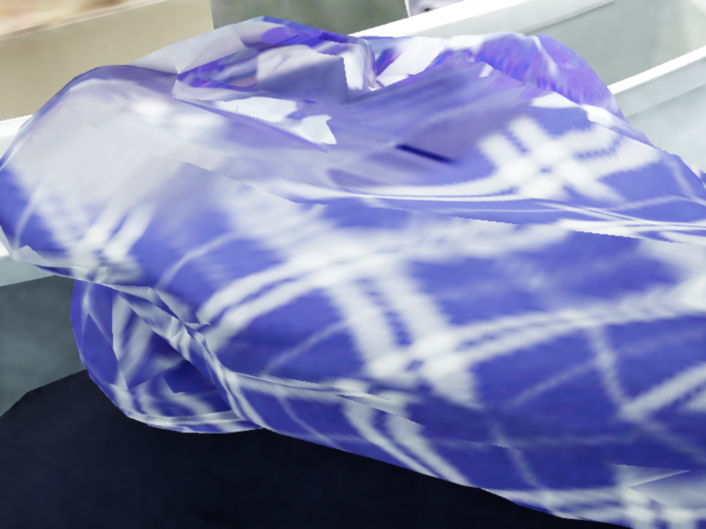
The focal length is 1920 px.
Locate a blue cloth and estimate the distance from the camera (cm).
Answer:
(538, 294), 48.7 cm

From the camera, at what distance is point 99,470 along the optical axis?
0.588 m

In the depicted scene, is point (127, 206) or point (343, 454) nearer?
point (127, 206)

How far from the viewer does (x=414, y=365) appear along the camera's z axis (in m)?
0.478

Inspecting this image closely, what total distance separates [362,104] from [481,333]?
113 millimetres

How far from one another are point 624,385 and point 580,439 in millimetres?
17

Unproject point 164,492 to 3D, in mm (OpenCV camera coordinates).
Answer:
(-57, 69, 583)

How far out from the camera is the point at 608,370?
1.556 ft

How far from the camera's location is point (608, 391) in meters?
0.472

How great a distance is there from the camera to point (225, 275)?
0.493 meters

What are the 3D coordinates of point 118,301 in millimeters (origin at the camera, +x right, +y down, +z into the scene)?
(-69, 11, 566)

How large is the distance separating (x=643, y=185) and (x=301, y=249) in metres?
0.104

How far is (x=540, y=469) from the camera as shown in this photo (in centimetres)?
47.5

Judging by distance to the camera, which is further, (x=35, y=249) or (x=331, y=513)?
(x=331, y=513)

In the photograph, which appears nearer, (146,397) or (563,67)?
(146,397)

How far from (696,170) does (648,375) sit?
0.537 ft

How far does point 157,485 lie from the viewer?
58.5 cm

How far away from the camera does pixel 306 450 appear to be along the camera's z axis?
23.14 inches
